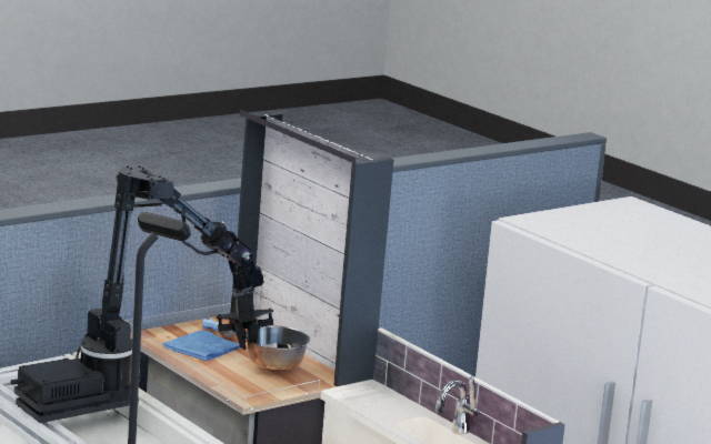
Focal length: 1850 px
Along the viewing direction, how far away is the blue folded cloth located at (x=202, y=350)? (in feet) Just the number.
11.3

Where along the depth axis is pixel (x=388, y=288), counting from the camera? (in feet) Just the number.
13.1

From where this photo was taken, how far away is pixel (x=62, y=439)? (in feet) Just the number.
10.0

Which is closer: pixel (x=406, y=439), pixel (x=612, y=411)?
pixel (x=406, y=439)

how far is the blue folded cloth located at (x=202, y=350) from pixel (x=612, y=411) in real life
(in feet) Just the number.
2.7

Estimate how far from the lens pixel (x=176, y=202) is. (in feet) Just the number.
10.5

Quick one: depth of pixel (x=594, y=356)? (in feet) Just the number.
12.1

